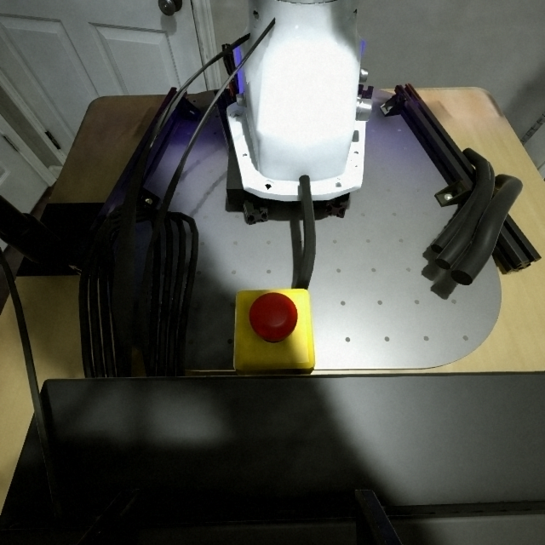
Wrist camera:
**Question:** Which of the emergency stop button at <283, 334> and pixel <190, 79> is at the greater distance from the camera?
**Answer:** pixel <190, 79>

**Question:** Estimate how far from the lens pixel <284, 364> is.
**Answer:** 24.4 cm

**Question:** Looking at this photo, what's the depth of pixel <94, 241>?
**Answer:** 32.9 cm

**Question:** For this image, determine the depth of pixel <319, 526>.
**Answer:** 15.8 cm

**Question:** What's the camera depth reading for pixel <232, 266>?
**Answer:** 35.2 cm

**Question:** Tell me the distance from the viewpoint to pixel <265, 122>.
**Answer:** 30.4 cm

**Question:** Depth of pixel <314, 82> from the viewer?
**Answer:** 29.1 cm

**Question:** Estimate the real-world distance between pixel <190, 79> and the emergency stop button at <283, 334>.
**Answer:** 26.6 cm

